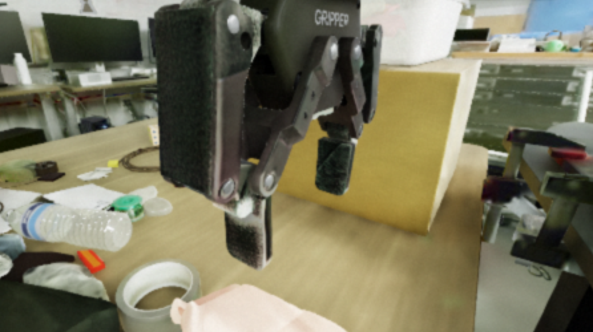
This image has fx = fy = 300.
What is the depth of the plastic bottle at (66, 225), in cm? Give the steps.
True span: about 19.9 cm
Edge pixels: (8, 218), (131, 233)
Span in pixels = sqrt((131 - 8)^2 + (233 - 218)^2) = 124 px
Depth = focal length * true span / span in pixels = 300 * 19.9 / 124 = 48.1 cm
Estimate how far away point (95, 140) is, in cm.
104.6
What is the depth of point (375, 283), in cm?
40.5
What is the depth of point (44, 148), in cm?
97.2
